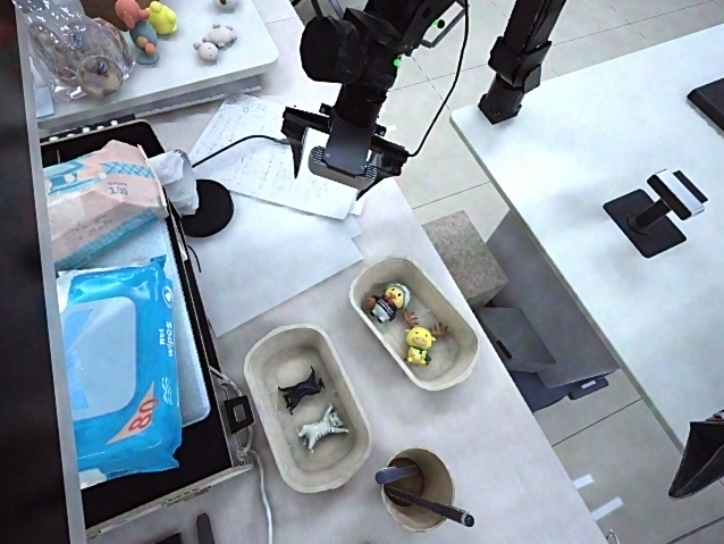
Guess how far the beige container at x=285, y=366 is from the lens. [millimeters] 542
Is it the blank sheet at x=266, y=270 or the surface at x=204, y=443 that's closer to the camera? surface at x=204, y=443
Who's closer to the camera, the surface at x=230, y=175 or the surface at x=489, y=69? surface at x=230, y=175
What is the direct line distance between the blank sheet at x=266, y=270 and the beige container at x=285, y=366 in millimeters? 144
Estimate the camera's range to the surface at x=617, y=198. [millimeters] 689
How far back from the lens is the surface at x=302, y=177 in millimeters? 662
